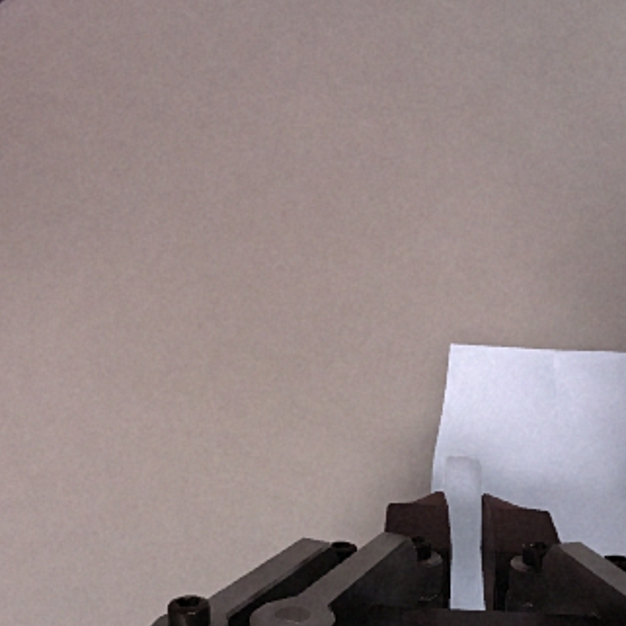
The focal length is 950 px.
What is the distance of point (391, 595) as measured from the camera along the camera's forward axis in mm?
146

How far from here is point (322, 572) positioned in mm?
148

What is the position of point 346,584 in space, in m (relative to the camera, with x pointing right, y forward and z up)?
(0.005, 0.133, -0.038)

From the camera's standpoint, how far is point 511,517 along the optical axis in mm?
188

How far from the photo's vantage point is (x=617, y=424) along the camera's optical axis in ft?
0.81

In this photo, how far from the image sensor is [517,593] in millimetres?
159

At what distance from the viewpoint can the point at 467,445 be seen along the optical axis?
0.791 ft

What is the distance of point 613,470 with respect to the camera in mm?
243

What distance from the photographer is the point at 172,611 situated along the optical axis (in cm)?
11.8

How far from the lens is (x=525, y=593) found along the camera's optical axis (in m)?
0.16
